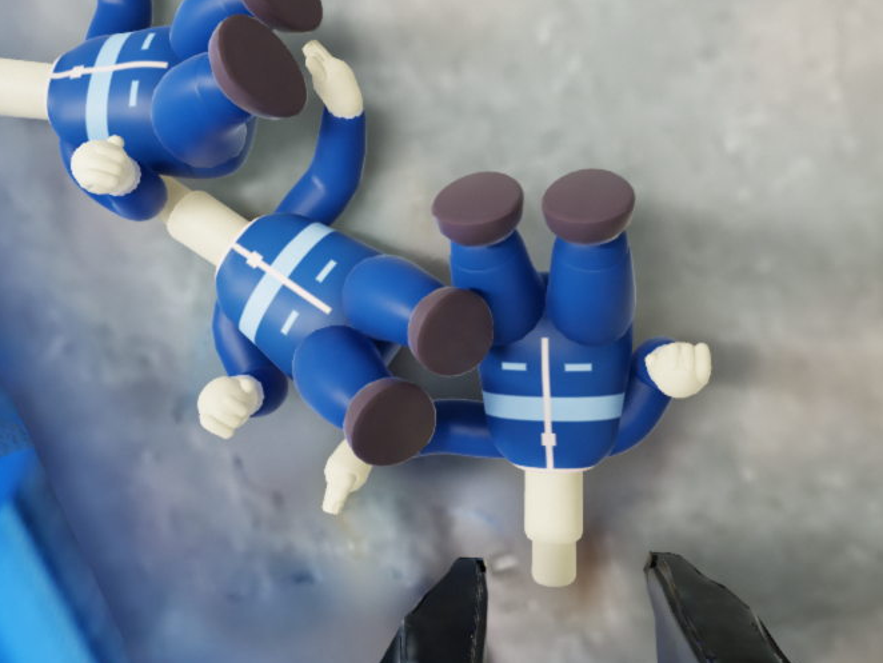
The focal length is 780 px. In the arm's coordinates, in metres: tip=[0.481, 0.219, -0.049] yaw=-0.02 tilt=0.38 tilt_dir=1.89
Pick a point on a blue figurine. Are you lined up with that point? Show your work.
Blue figurine: pixel (603, 394)
Spot straight below the gripper: (566, 537)
Offset right in the image ≈ 0.006 m
Offset up in the image ≈ 0.021 m
Image right, in the arm's axes = (cos(yaw), sin(yaw)) = (cos(-0.02), sin(-0.02)) = (1.000, -0.020)
Image up, in the arm's axes = (-sin(yaw), cos(yaw)) = (0.020, 1.000)
Move = offset right × image right + offset up × image up = 0.006 × (1.000, -0.020) + 0.021 × (0.020, 1.000) = (0.006, 0.021) m
New position = tip + move = (0.481, 0.219) + (0.006, 0.021) = (0.487, 0.240) m
Distance to move = √(0.006² + 0.021²) = 0.022 m
Lined up (within 0.02 m)? 0.022 ≥ 0.02, so no
